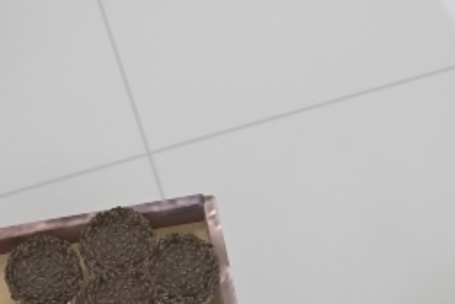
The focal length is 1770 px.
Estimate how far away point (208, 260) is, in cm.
166.7
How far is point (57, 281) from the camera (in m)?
1.658
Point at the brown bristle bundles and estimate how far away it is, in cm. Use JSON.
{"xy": [105, 244], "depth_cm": 167.5}
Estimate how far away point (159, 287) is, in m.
1.653
